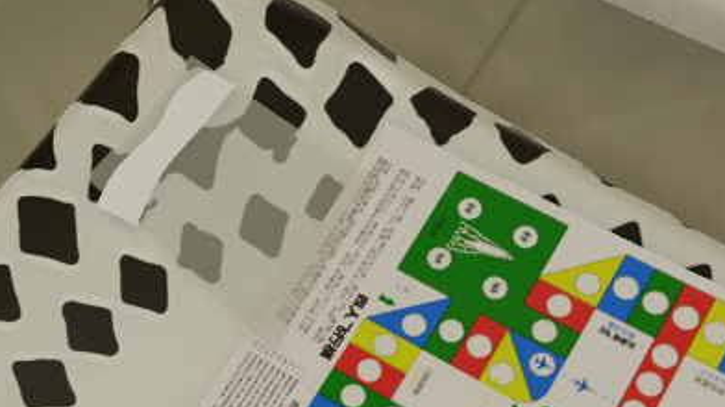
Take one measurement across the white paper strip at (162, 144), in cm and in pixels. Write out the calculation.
Real size ≈ 8.3 cm
Edges: (114, 214), (212, 74)
Size in pixels = √((212 − 114)² + (214 − 74)²) = 171 px
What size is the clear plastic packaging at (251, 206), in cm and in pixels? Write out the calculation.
Real size ≈ 8.7 cm
Edges: (199, 286), (301, 131)
Size in pixels = √((301 − 199)² + (286 − 131)²) = 186 px
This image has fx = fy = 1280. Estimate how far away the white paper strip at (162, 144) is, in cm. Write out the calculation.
Depth = focal length × real size / size in pixels = 1280 × 8.3 / 171 = 62.1 cm
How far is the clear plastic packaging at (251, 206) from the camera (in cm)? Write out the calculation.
Depth = focal length × real size / size in pixels = 1280 × 8.7 / 186 = 59.9 cm
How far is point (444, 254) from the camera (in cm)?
56.0
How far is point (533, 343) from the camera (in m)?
0.54
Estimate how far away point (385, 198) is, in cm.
57.5
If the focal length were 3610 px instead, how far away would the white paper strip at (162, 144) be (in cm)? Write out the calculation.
Depth = focal length × real size / size in pixels = 3610 × 8.3 / 171 = 175.2 cm
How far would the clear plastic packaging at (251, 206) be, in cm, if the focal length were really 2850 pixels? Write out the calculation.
Depth = focal length × real size / size in pixels = 2850 × 8.7 / 186 = 133.3 cm
